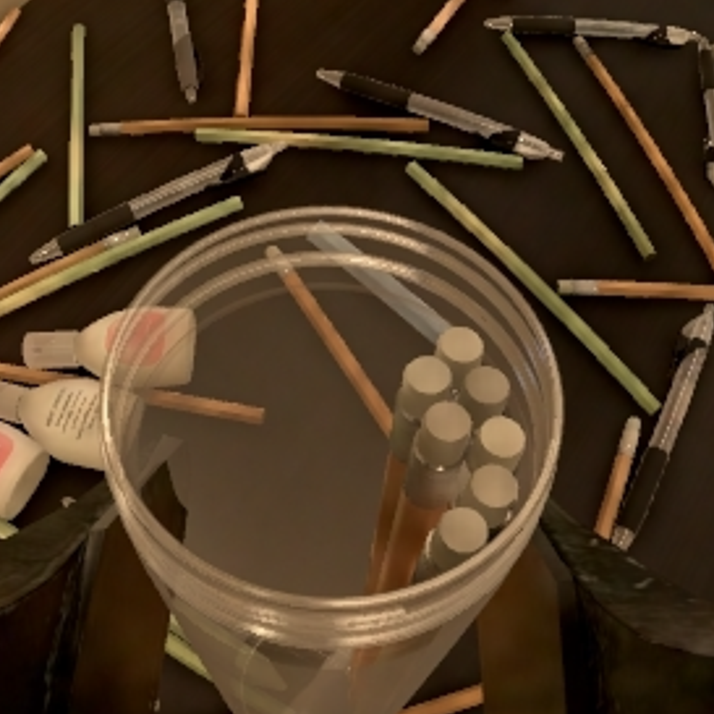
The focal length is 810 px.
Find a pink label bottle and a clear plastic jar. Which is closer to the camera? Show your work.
Pink label bottle: at (3, 472), depth: about 32.8 cm
Clear plastic jar: at (262, 438), depth: about 15.9 cm
Comparison: 15.9 < 32.8
Closer to the camera: clear plastic jar
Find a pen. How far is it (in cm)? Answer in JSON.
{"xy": [636, 508], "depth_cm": 31.1}
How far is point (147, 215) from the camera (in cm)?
39.6
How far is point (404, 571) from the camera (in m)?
0.139
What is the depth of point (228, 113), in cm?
41.9
